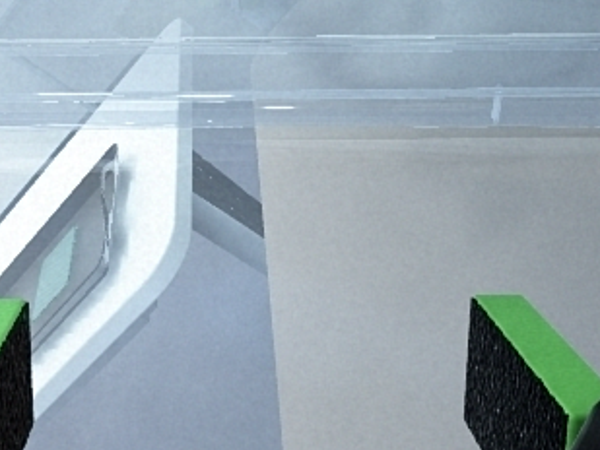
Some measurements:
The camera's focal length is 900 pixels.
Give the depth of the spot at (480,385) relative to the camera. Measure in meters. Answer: Its depth is about 0.149 m.
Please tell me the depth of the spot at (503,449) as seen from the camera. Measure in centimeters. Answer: About 13.8 cm from the camera.
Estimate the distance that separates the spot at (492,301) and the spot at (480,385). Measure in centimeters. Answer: About 1.3 cm, straight-line.
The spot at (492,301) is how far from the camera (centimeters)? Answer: That's 15.0 cm.
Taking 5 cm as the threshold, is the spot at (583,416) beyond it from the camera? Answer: Yes
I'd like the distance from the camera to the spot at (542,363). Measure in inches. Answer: 5.0 in or so.
